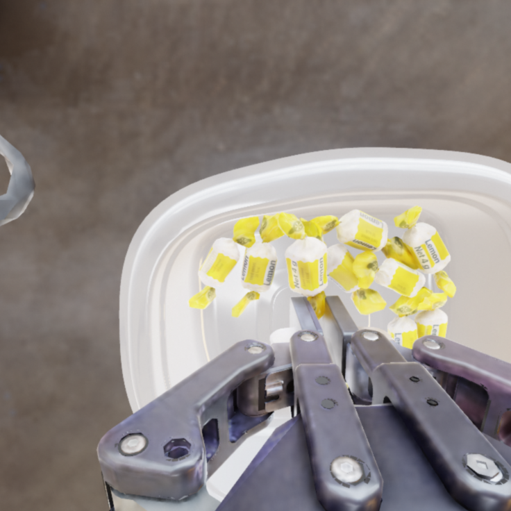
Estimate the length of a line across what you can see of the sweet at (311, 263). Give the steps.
Actual size: about 1.6 cm
Edges: (287, 268), (326, 261)
Size in the image = sqrt((326 - 287)^2 + (268 - 261)^2) = 40 px
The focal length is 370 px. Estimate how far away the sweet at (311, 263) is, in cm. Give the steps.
Depth = focal length * actual size / size in the image = 370 * 1.6 / 40 = 14.8 cm
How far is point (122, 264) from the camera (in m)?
0.187
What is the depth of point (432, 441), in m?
0.075
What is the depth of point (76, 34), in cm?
15.5
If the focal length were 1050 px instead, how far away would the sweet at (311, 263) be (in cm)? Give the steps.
Depth = focal length * actual size / size in the image = 1050 * 1.6 / 40 = 42.0 cm
